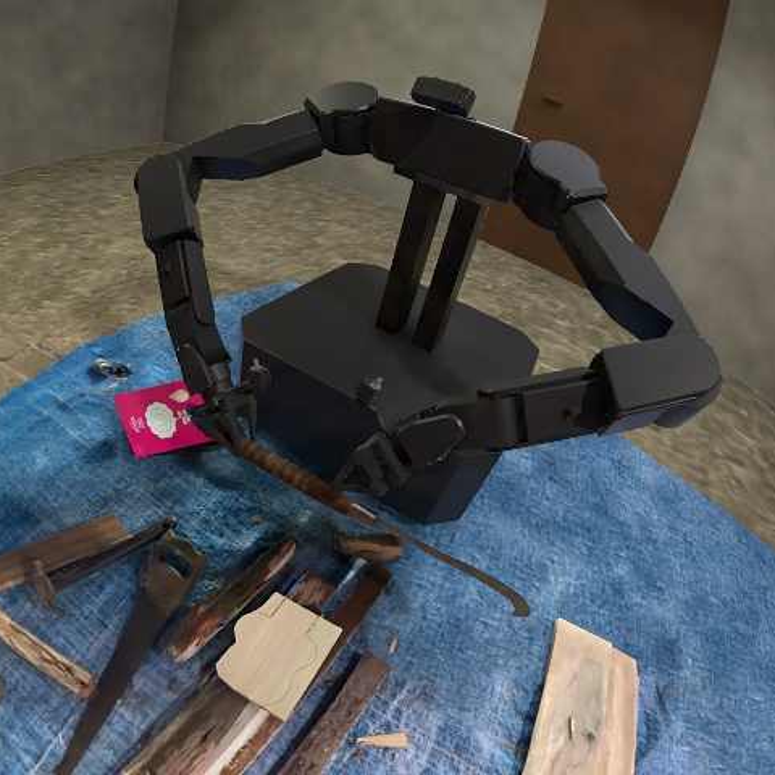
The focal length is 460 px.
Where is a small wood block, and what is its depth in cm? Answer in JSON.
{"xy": [378, 551], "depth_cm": 78.5}
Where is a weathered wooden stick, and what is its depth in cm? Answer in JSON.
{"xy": [41, 651], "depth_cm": 54.2}
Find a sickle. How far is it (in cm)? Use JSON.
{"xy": [278, 472], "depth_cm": 69.1}
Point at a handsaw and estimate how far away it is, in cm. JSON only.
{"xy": [129, 651], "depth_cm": 60.0}
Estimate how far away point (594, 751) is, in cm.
51.5
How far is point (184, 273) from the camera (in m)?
0.694
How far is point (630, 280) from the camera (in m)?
0.495
